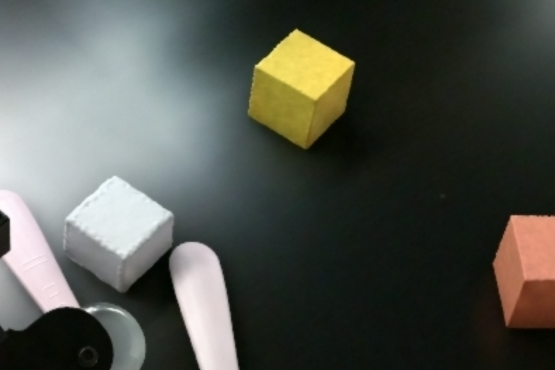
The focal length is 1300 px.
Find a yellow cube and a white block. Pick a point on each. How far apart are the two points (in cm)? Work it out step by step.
Yellow cube: at (285, 85), depth ≈ 60.9 cm
White block: at (116, 218), depth ≈ 54.7 cm
Offset in the image plane ≈ 8.8 cm
Depth offset = 60.9 - 54.7 = 6.2 cm
Total distance = sqrt(offset in the image plane^2 + depth offset^2) = sqrt(8.8^2 + 6.2^2) = 10.8 cm
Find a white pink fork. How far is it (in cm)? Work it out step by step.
Position in the image: (217, 360)
Edges: (188, 335), (232, 324)
Apparent span = sqrt((232 - 188)^2 + (335 - 324)^2) = 45 px
Actual span ≈ 1.9 cm
Depth = focal length * actual span / apparent span = 1300 * 1.9 / 45 = 54.9 cm
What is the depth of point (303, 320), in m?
0.557
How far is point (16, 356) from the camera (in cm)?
36.8
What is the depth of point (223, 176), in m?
0.607
